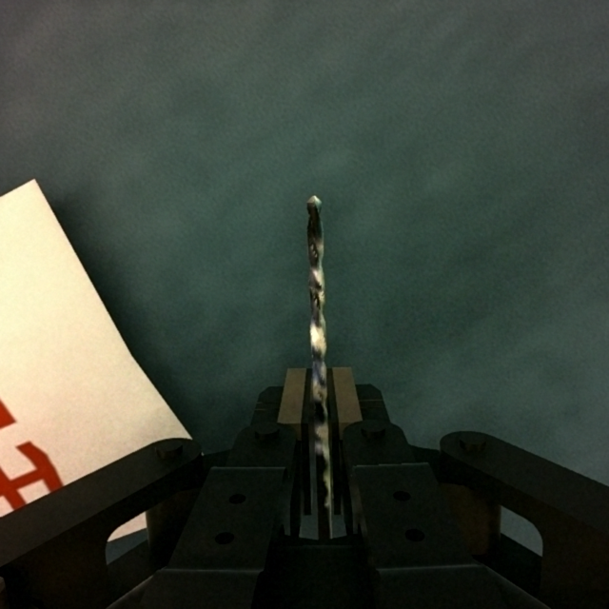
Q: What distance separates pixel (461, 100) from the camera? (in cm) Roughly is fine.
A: 17 cm
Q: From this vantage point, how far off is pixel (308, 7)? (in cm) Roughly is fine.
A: 16 cm
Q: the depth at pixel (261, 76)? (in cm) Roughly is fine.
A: 17 cm
